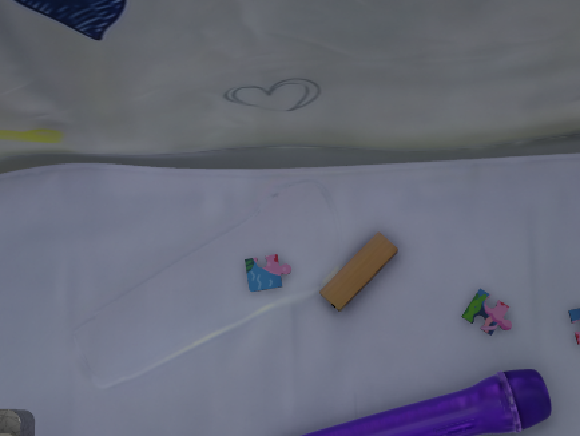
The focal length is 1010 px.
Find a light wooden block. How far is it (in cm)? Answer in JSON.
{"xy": [380, 250], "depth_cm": 88.0}
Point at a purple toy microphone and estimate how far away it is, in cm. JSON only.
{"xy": [469, 417], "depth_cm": 81.4}
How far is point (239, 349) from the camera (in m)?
0.890
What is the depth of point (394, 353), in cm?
87.5
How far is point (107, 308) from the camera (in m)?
0.911
